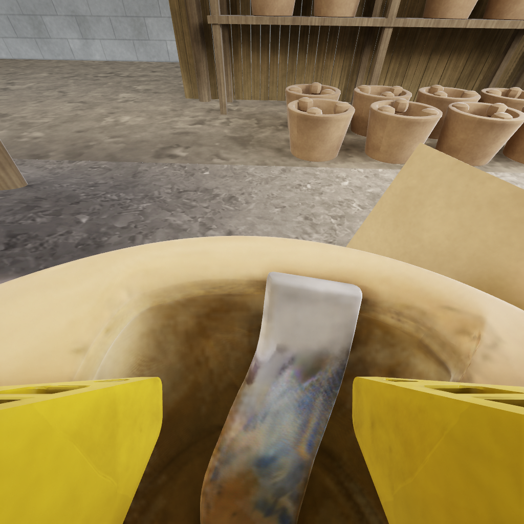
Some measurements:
**Question:** Sideways adjustment for the spot at (160, 313)?
**Answer:** left: 5 centimetres

**Question:** how far are the fingertips from the spot at (510, 330)?
**Answer:** ~9 centimetres

**Question:** I need to know whether the spot at (356, 331) is less than 12 centimetres from the hand's fingertips. Return a boolean.
**Answer:** true

**Question:** Please tell me how far I should go up or down in the end effector's frame to center on the spot at (160, 313).
**Answer:** up: 1 centimetre

**Question:** In the direction the fingers point, how far is the spot at (160, 313) ahead of the jaws?
**Answer:** ~5 centimetres

